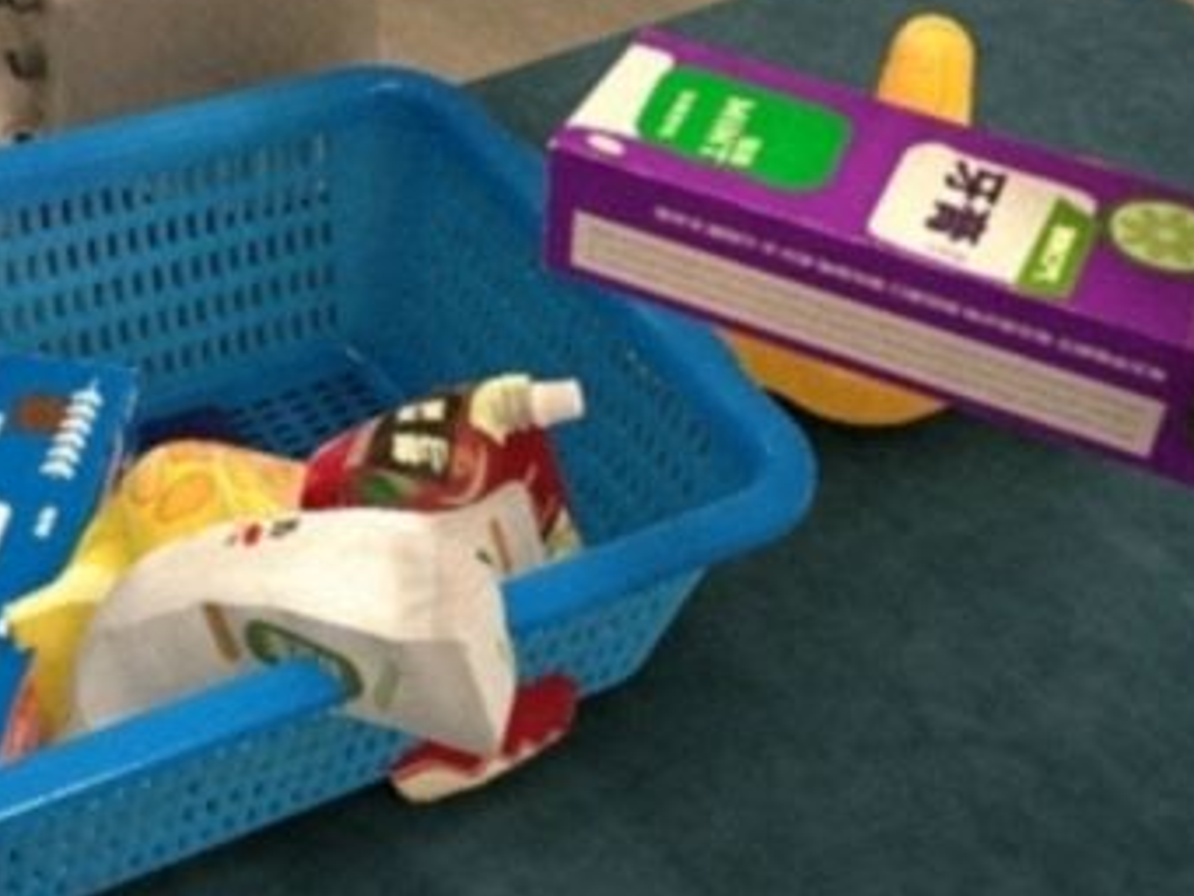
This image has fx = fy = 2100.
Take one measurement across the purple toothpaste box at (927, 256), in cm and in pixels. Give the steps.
Actual size: about 6.5 cm
Edges: (889, 384), (966, 126)
Apparent size = sqrt((966 - 889)^2 + (384 - 126)^2) = 269 px
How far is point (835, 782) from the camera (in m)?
0.691
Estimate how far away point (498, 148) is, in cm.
74.0
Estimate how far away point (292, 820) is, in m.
0.657
